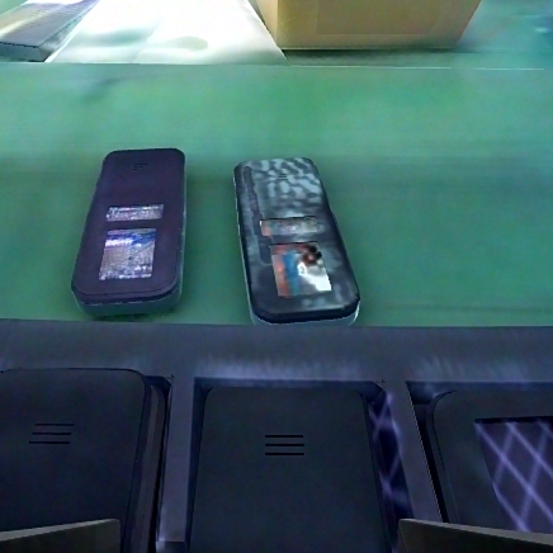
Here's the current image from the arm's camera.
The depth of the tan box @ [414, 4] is 0.441 m.
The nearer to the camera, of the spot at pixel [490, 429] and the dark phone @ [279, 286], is the spot at pixel [490, 429].
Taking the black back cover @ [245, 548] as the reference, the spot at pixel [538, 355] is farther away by 0.028 m.
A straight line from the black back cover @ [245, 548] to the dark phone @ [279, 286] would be 0.117 m long.
